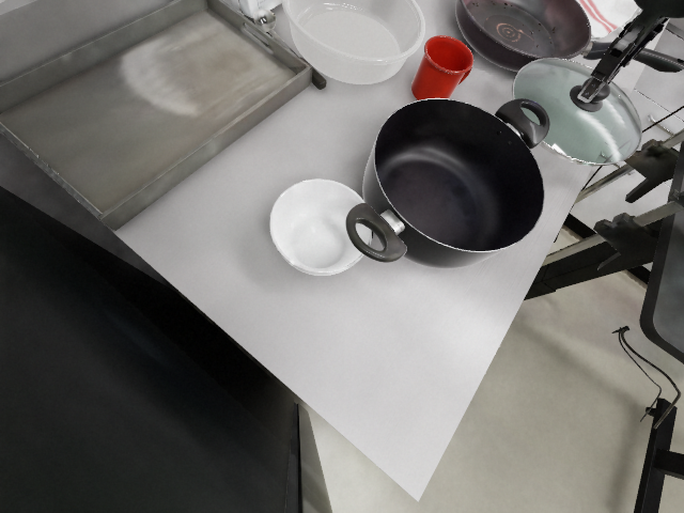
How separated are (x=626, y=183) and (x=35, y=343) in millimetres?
1883

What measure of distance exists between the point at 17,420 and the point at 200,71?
555 mm

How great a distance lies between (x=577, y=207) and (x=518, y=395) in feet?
3.278

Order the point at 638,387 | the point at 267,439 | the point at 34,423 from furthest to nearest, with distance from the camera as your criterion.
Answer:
the point at 638,387, the point at 267,439, the point at 34,423

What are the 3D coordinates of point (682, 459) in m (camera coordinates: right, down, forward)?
(1.280, 0.762, 1.105)

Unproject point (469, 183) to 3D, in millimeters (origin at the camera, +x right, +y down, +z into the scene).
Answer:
(225, -129, 518)

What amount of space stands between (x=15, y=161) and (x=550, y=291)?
3.810 feet

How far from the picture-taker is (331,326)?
0.403 m

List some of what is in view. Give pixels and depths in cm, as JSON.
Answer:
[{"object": "grey tray", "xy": [182, 112], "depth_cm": 47.7}, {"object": "white bowl", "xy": [319, 215], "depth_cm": 44.0}, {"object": "red cup", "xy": [449, 66], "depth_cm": 56.4}, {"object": "black pot", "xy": [480, 183], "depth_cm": 51.3}]

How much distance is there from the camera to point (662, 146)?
513 millimetres

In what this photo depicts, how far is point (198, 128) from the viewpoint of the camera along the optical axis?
1.546 feet

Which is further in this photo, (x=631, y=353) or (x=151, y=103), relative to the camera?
(x=631, y=353)

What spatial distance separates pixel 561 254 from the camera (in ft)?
1.862

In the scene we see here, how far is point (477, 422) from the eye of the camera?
126.2 centimetres

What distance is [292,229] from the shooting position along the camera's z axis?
425 mm

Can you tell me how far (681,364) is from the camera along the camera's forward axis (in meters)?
1.508

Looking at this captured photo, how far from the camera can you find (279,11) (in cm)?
60.0

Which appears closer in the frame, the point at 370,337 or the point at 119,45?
the point at 370,337
